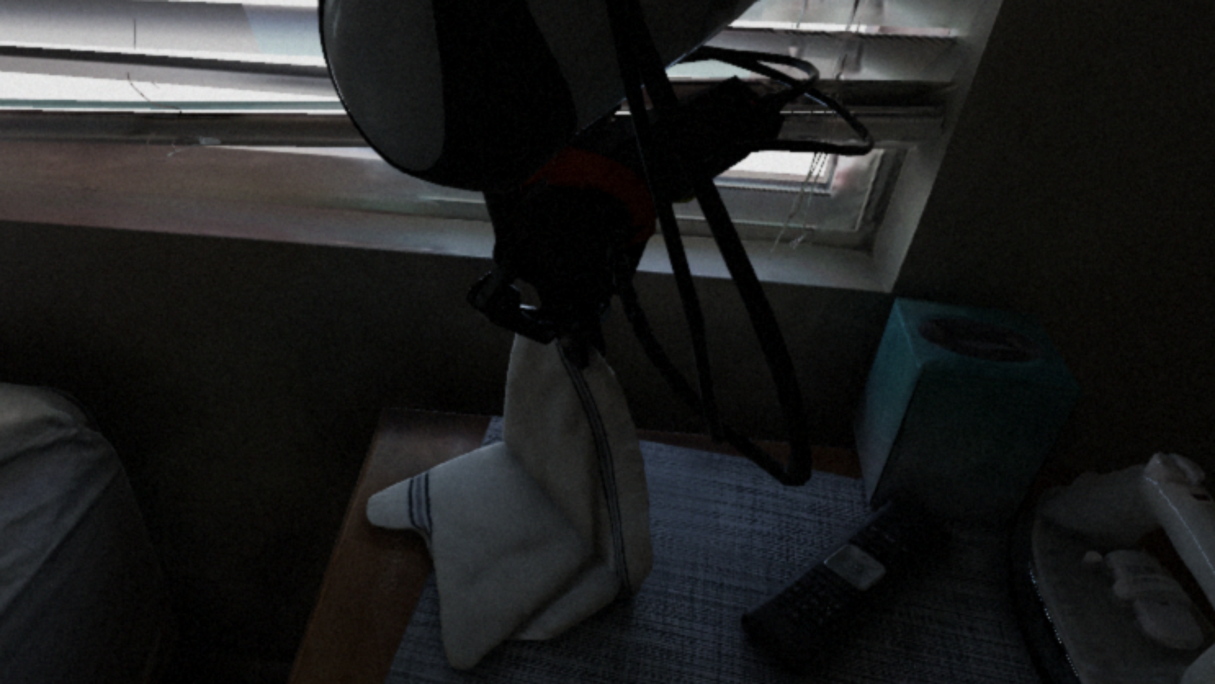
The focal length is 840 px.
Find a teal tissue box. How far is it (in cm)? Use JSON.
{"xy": [931, 413], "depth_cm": 62.1}
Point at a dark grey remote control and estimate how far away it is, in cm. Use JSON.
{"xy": [878, 568], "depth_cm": 60.1}
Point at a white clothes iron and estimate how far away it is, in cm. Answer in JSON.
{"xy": [1132, 681], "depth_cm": 49.9}
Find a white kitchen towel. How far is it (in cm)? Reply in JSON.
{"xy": [522, 521], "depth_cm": 65.0}
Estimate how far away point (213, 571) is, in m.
1.095
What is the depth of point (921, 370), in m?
0.604
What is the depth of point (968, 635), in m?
0.590
